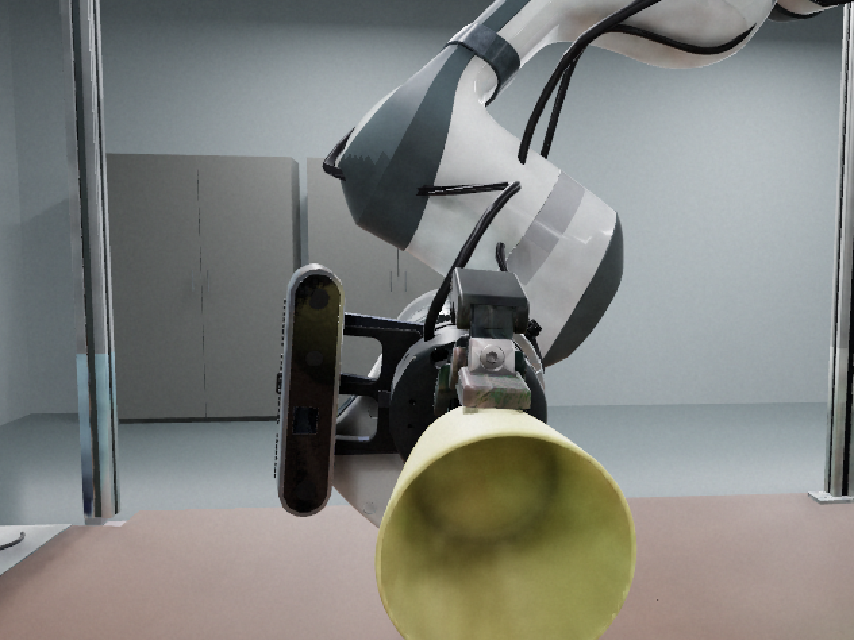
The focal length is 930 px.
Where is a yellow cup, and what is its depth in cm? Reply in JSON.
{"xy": [491, 542], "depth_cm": 35.1}
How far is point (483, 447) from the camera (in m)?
0.346
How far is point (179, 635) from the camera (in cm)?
95.7
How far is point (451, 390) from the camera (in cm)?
36.4
